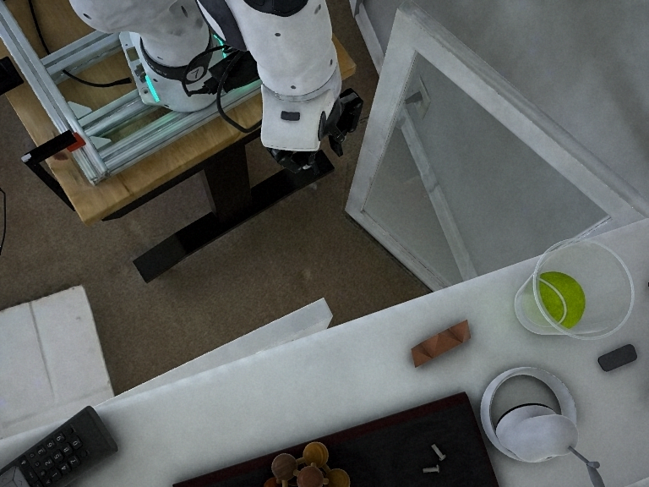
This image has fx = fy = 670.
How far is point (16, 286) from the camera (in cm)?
189.6
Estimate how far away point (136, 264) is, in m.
1.806
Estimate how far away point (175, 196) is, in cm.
198.4
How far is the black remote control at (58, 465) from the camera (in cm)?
63.1
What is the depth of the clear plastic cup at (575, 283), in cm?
62.9
